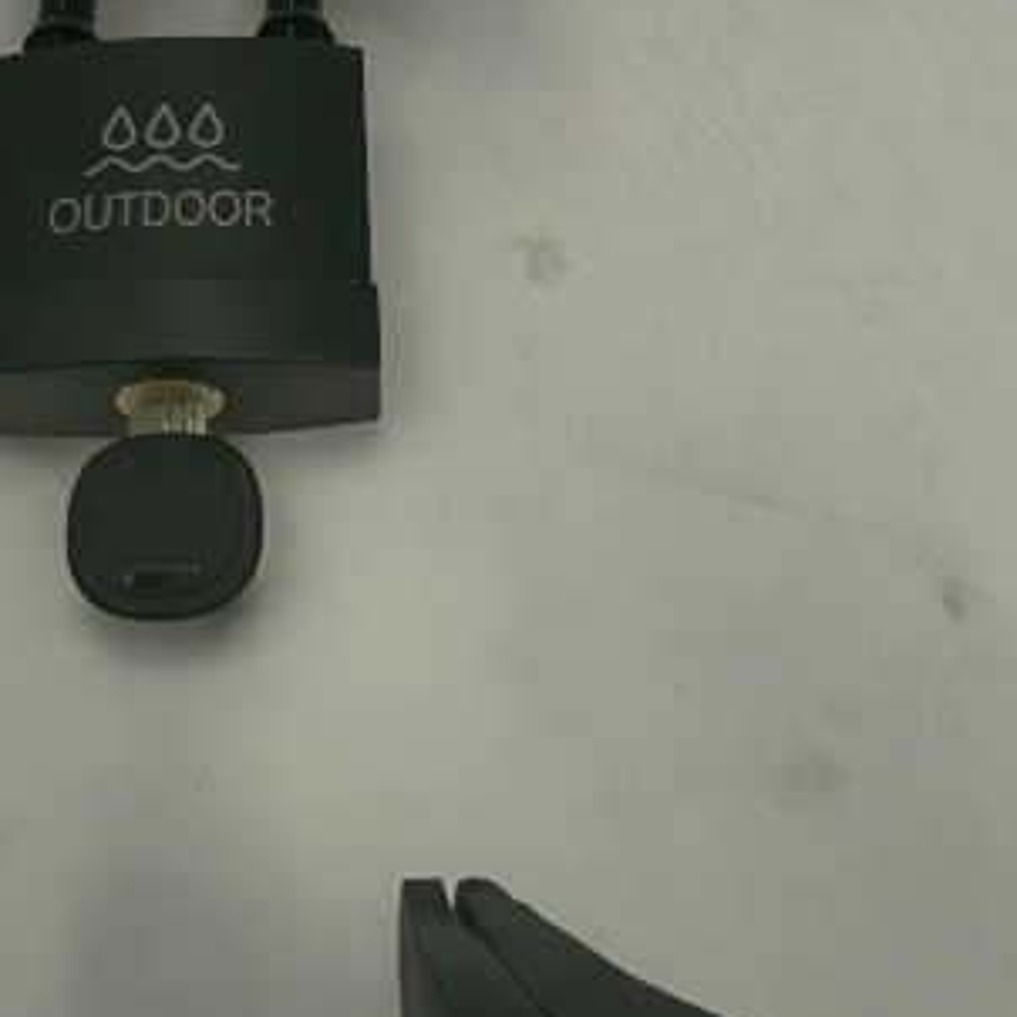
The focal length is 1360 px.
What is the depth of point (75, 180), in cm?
17.9
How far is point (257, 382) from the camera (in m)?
0.173
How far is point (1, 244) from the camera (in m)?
0.177
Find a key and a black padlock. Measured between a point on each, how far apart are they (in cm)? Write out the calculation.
Key: at (183, 516), depth ≈ 16.9 cm
Black padlock: at (237, 260), depth ≈ 17.3 cm
Gap across the image ≈ 3.3 cm
Depth gap = 17.3 - 16.9 = 0.4 cm
Straight-line distance = √(gap across the image² + depth gap²) = √(3.3² + 0.4²) = 3.3 cm
